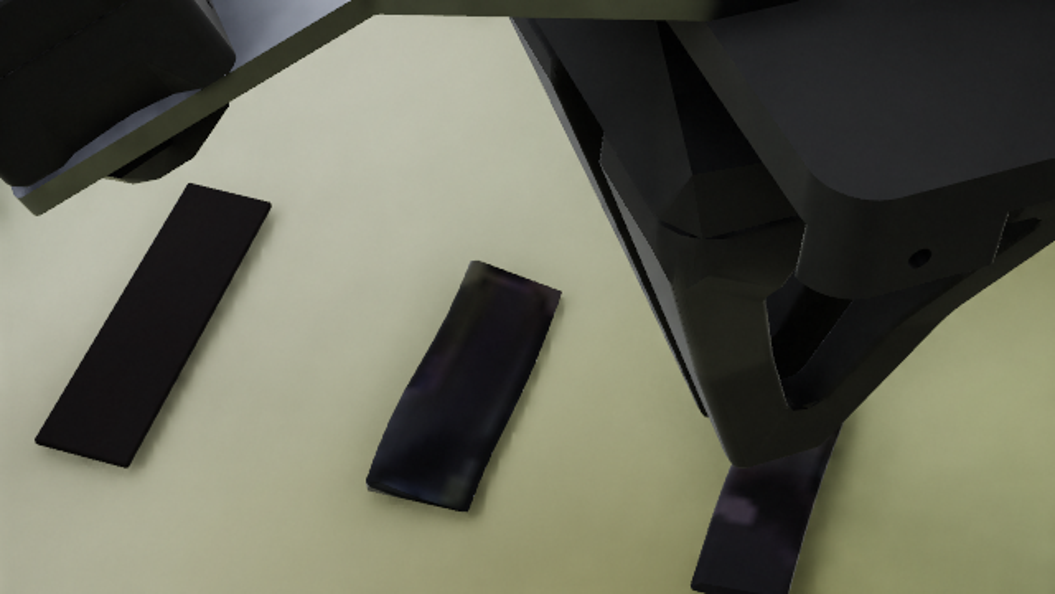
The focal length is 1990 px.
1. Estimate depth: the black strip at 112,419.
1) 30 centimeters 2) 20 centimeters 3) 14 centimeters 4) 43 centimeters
1
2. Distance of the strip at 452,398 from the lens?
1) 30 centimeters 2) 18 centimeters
1
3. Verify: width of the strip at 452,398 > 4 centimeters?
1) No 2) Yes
1
